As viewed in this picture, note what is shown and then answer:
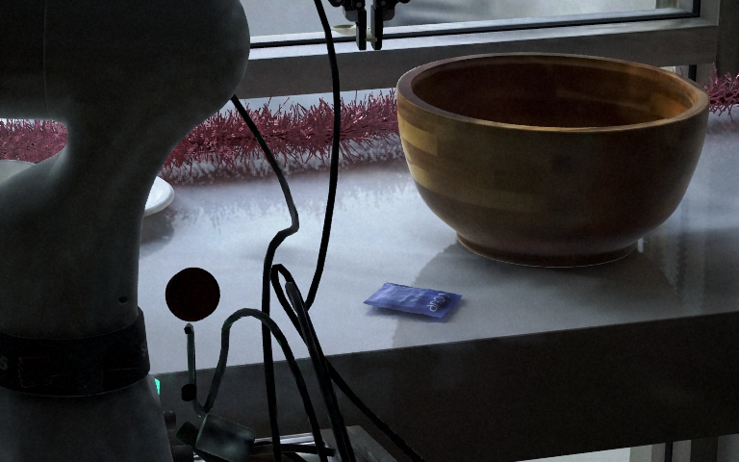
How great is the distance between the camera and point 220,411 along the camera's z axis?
2.408 meters

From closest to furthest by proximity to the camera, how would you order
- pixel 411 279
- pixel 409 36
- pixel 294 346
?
pixel 294 346 → pixel 411 279 → pixel 409 36

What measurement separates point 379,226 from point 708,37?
0.744m

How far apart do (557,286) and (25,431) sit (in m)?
0.826

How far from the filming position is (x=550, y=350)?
2.509 m

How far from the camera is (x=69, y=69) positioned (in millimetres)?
1864

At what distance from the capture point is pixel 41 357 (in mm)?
1898

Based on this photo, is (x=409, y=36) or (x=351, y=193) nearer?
(x=351, y=193)

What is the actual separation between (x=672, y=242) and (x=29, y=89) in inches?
40.46

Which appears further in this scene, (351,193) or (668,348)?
(351,193)

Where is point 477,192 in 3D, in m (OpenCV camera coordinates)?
(0.099, -0.036, 2.617)

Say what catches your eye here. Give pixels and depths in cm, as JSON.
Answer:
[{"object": "large wooden bowl", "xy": [574, 197], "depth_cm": 259.6}, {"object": "red tinsel garland", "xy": [276, 130], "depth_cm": 297.9}, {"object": "blue packet", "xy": [382, 297], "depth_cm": 255.1}]

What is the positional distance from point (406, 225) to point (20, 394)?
91.7 centimetres

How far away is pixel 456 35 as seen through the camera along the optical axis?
3.301 m

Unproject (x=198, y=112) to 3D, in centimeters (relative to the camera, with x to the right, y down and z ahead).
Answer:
(-11.3, -7.8, 189.2)

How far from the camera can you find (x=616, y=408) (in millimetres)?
2551

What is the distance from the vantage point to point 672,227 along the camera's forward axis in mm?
2803

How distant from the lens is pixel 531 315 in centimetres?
254.3
